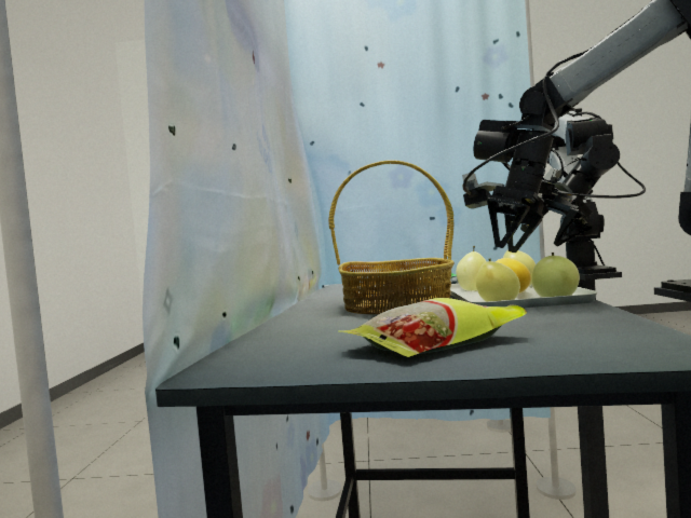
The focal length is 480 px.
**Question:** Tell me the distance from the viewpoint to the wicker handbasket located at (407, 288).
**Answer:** 840 millimeters

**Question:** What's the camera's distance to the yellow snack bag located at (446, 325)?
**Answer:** 566 millimeters

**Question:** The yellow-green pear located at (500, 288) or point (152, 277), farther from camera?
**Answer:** the yellow-green pear located at (500, 288)

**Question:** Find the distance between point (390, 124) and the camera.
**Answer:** 1491 millimeters

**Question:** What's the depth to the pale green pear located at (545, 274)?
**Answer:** 828 millimeters

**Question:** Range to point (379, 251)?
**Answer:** 1515 millimeters

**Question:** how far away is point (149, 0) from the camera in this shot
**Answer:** 516 millimeters

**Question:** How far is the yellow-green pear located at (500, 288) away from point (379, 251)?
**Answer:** 712 millimeters

